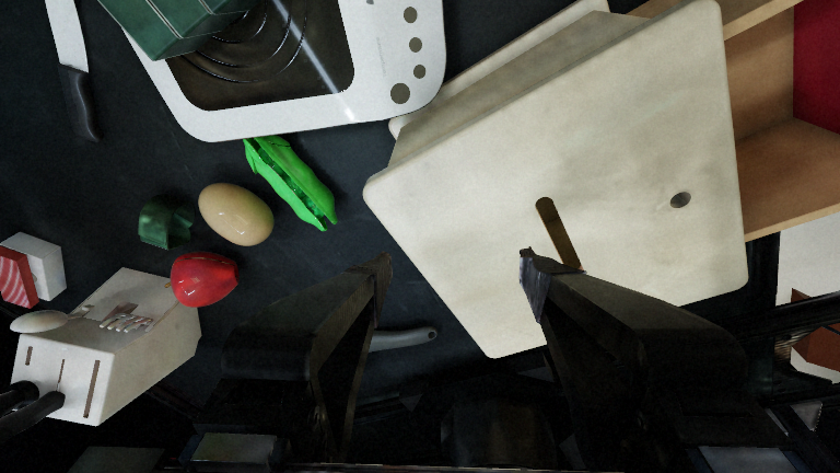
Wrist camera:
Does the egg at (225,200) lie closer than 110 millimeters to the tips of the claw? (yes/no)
No

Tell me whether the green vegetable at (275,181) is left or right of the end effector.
Left

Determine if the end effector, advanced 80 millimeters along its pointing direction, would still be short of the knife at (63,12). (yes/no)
Yes

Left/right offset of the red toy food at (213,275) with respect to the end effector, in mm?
Left 208 millimeters

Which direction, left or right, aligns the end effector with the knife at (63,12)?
Left

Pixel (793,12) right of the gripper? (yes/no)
Yes

